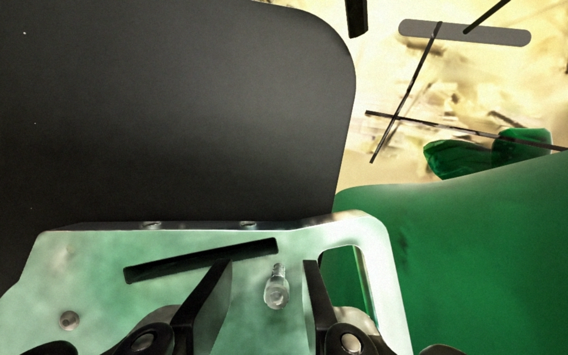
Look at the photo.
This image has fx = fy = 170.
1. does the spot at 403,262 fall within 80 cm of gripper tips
Yes.
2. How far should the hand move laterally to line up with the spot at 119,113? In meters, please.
0.113 m left.
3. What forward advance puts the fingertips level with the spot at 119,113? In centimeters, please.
4.3 cm.
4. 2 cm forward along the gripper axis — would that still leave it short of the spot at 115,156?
Yes.
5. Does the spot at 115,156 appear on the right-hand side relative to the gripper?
No.
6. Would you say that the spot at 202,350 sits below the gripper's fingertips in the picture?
Yes.
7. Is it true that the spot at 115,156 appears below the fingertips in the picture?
No.
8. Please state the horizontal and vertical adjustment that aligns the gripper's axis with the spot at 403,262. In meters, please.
0.240 m right, 0.125 m down.
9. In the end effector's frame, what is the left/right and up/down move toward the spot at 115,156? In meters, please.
0.117 m left, 0.064 m up.
